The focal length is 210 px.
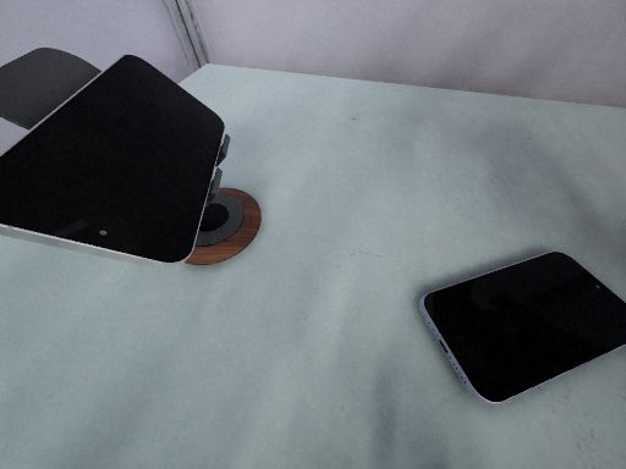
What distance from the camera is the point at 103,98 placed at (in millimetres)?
113

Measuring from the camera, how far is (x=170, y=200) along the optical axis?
115 millimetres

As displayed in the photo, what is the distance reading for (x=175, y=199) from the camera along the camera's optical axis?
0.117 metres

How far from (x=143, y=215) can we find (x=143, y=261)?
23mm

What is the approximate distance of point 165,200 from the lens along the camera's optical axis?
11.3 cm

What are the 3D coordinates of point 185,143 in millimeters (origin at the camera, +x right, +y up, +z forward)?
(-87, 62, 140)

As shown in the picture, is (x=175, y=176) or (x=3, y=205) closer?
(x=3, y=205)

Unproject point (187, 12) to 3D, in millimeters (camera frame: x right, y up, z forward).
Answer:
(-241, 427, 399)

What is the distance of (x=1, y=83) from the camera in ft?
0.301

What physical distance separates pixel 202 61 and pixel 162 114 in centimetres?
46.4

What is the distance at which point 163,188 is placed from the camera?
11.5 centimetres

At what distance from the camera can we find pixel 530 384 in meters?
0.128

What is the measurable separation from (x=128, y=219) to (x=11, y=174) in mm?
35

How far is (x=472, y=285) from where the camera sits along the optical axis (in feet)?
0.542

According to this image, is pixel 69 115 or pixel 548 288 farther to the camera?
pixel 548 288
